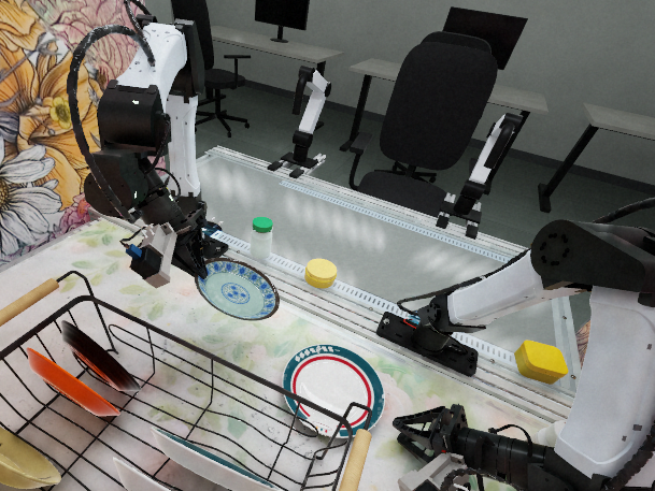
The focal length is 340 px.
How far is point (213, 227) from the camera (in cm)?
93.8
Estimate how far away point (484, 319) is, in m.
0.532
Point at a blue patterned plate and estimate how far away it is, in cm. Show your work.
Pixel: (243, 288)
Edge pixels: (207, 274), (277, 309)
Apparent size = sqrt((277 - 207)^2 + (309 - 274)^2) = 78 px
True size ≈ 13.6 cm
Distance = focal length * true size / apparent size = 340 * 13.6 / 78 = 59.3 cm
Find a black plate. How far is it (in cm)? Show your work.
Pixel: (79, 345)
Edge pixels: (62, 329), (134, 391)
Apparent size = sqrt((134 - 62)^2 + (391 - 329)^2) = 95 px
True size ≈ 13.1 cm
Distance = focal length * true size / apparent size = 340 * 13.1 / 95 = 46.9 cm
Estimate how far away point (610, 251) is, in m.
0.303
